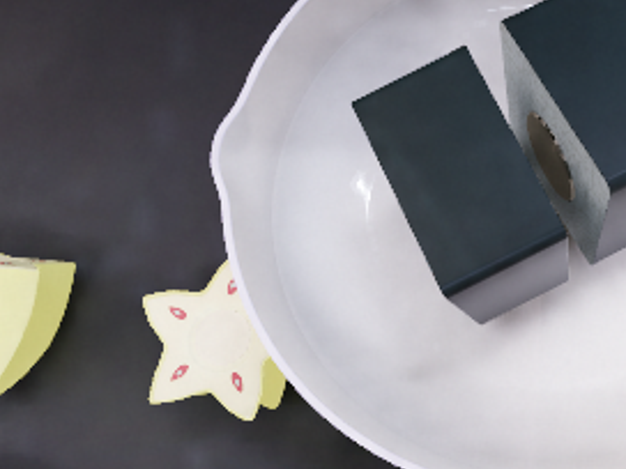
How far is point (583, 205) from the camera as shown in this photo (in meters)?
0.092

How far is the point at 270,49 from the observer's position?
11.9 centimetres

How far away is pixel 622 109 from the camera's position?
3.09 inches

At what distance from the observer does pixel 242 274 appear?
10.6 centimetres

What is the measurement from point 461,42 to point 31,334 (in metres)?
0.173

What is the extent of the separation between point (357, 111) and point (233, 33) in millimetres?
166

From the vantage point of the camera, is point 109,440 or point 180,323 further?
point 109,440

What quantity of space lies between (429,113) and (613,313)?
0.057 meters

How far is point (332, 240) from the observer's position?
0.420 ft

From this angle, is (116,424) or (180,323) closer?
(180,323)

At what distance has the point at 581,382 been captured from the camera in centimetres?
10.1

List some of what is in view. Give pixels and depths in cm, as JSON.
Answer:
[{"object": "dark rectangular block", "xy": [417, 127], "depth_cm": 9.1}]

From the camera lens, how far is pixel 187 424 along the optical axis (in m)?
0.208

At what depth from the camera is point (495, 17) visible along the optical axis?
0.426 feet

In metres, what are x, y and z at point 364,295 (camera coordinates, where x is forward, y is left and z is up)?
(0.123, -0.012, -0.013)

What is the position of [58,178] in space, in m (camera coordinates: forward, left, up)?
(0.256, 0.082, 0.018)

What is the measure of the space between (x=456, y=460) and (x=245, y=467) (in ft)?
0.382
